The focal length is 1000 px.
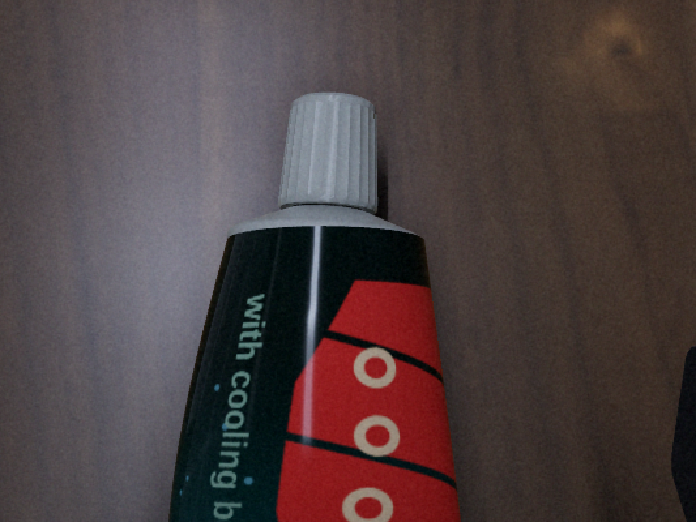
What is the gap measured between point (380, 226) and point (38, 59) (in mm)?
92

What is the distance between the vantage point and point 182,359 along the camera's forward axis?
20.3cm

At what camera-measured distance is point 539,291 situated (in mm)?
207

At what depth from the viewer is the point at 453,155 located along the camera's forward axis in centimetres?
21.3

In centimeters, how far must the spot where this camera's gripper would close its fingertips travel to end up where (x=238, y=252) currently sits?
7.9

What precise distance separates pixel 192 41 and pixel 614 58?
0.091 meters

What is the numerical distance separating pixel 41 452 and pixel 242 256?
62mm

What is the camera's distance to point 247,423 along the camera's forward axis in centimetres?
16.9

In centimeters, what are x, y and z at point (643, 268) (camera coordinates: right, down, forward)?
(6.1, 0.1, 20.8)

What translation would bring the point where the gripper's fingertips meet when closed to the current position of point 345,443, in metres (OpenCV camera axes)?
(0.006, 0.016, 0.067)

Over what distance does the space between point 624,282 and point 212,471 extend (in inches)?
3.68

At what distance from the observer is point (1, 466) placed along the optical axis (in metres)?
0.197

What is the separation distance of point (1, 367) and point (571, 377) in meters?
0.115

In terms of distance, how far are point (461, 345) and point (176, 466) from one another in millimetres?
63

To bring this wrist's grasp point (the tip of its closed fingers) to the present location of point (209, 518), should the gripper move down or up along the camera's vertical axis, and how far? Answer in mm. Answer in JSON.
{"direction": "down", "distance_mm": 30}

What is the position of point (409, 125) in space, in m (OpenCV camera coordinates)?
(0.013, -0.029, 0.214)

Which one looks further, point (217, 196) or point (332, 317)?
point (217, 196)

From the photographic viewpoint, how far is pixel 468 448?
200 mm

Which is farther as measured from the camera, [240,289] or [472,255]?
[472,255]

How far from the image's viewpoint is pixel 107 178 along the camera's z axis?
0.210 metres

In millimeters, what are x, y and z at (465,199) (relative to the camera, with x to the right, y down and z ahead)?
(25, -13, 211)

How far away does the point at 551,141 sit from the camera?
21.4cm

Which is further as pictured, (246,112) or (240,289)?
(246,112)

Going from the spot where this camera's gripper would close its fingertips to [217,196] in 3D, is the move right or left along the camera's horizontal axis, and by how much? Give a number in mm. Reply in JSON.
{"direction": "left", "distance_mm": 21}

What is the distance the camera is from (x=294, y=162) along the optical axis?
0.184m
